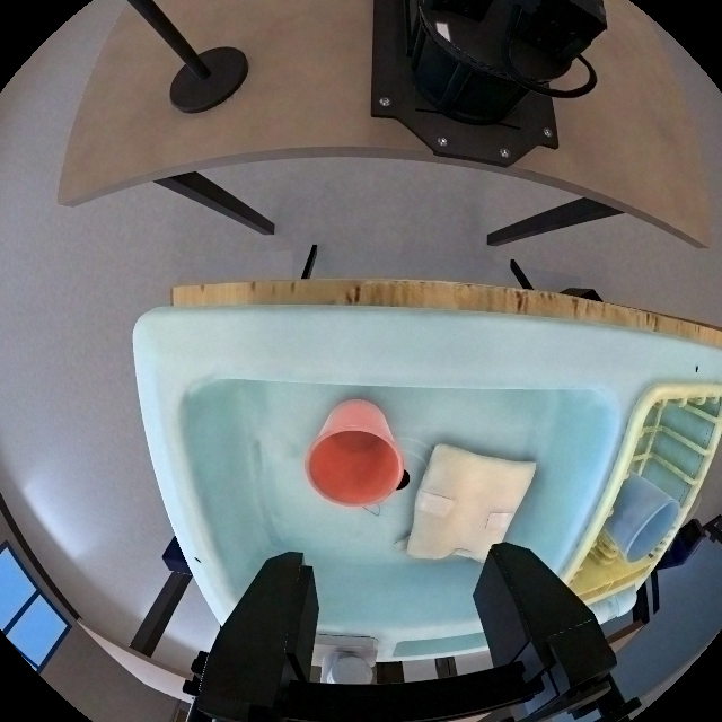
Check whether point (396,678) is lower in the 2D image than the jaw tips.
Yes.
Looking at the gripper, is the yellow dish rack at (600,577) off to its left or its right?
Right.
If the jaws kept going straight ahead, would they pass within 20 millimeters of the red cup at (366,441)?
Yes.
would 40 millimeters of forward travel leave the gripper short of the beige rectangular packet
Yes.
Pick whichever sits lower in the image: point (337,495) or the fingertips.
The fingertips.
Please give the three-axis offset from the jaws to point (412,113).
26 millimeters right, 223 millimeters up, 148 millimeters forward.
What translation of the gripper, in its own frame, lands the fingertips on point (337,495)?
23 millimeters left, 11 millimeters down, 59 millimeters forward.
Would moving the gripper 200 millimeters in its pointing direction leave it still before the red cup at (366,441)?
No.
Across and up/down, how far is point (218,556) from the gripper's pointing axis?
92 millimeters left, 56 millimeters down.
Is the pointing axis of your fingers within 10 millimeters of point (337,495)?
No.
